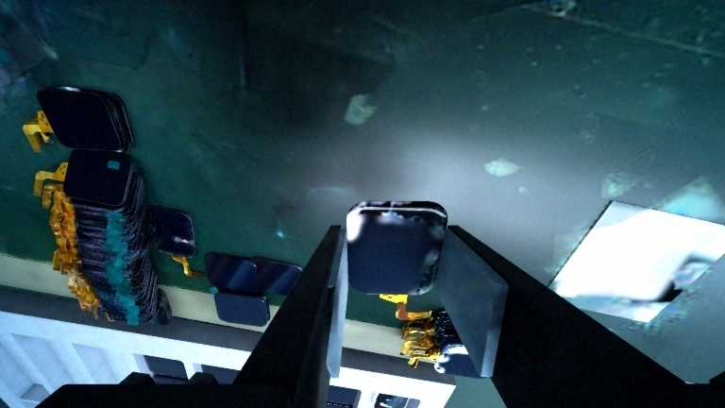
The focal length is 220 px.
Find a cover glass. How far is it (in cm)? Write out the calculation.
Pixel: (246, 304)
Edges: (215, 303), (267, 315)
Span in the image = sqrt((267 - 215)^2 + (315 - 303)^2) = 53 px
Actual span: about 4.7 cm
Distance = focal length * actual span / span in the image = 220 * 4.7 / 53 = 19.5 cm
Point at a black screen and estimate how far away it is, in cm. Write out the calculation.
Pixel: (110, 176)
Edges: (81, 199), (87, 149)
Span in the image = sqrt((87 - 81)^2 + (199 - 149)^2) = 50 px
Actual span: about 3.4 cm
Distance = focal length * actual span / span in the image = 220 * 3.4 / 50 = 15.0 cm
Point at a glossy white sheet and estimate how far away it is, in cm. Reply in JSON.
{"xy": [636, 282], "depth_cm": 17.1}
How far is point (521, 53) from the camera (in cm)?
11.8
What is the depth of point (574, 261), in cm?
16.6
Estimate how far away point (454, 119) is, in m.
0.133
